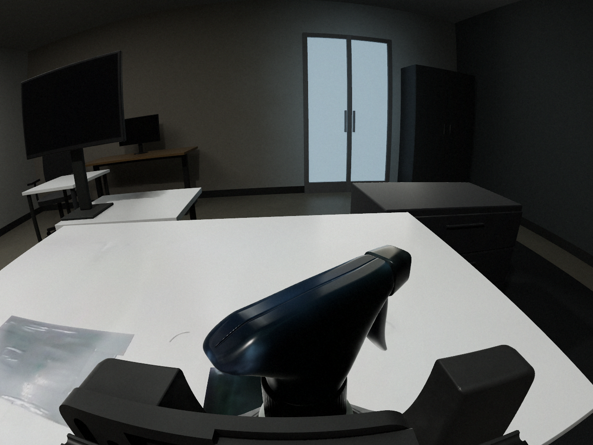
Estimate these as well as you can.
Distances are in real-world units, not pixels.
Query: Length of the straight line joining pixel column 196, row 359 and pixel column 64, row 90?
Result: 1.086 m or so.
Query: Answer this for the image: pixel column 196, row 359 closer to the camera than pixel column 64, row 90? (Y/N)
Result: Y
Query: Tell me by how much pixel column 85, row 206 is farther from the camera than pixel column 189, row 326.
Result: 0.564 m more distance.
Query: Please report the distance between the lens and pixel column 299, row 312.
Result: It's roughly 0.076 m from the lens.
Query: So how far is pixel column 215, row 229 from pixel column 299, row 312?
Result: Around 0.766 m, point to point.
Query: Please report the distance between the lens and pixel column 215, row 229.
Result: Pixel column 215, row 229 sits about 0.807 m away.
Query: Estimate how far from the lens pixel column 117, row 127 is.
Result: 0.867 m from the camera.
